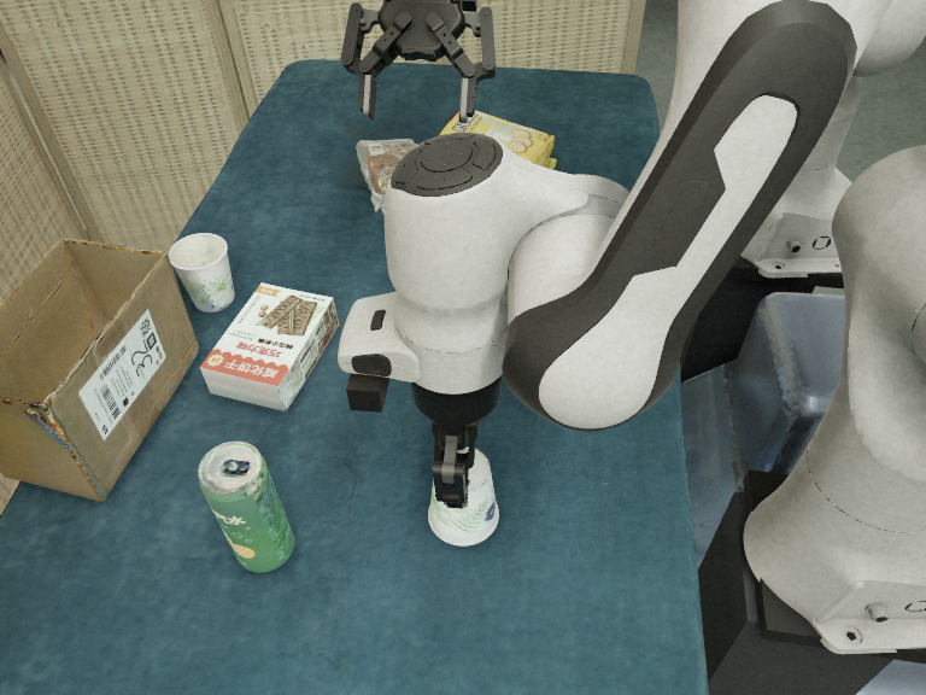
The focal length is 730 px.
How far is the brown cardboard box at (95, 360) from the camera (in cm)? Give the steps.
Real size ≈ 27.6 cm
Edge pixels: (78, 495), (110, 245)
Apparent size = √((110 − 78)² + (495 − 245)²) = 252 px
Distance = focal length × real size ÷ apparent size = 730 × 27.6 ÷ 252 = 80.0 cm
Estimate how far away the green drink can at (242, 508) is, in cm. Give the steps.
Real size ≈ 5.4 cm
Edge pixels: (218, 521), (276, 492)
Apparent size = √((276 − 218)² + (521 − 492)²) = 65 px
Distance = focal length × real size ÷ apparent size = 730 × 5.4 ÷ 65 = 60.6 cm
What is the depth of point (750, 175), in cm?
33.7
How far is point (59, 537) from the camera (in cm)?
74.4
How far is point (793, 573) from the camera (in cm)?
64.9
